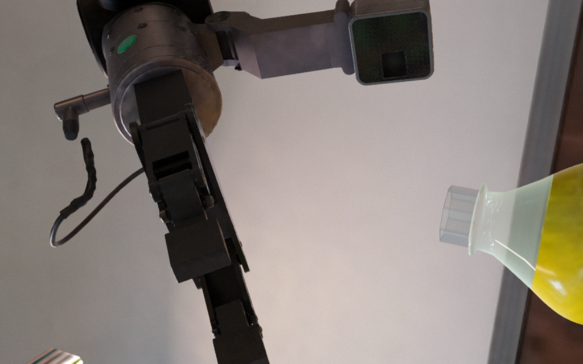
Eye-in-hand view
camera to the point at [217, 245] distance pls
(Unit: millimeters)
219 mm
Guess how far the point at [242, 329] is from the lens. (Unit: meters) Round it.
0.26 m
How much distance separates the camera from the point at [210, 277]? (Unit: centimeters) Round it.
30 cm
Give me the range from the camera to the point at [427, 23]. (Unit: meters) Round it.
0.34 m
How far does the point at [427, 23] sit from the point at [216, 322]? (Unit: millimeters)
182 mm
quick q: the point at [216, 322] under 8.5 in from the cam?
no
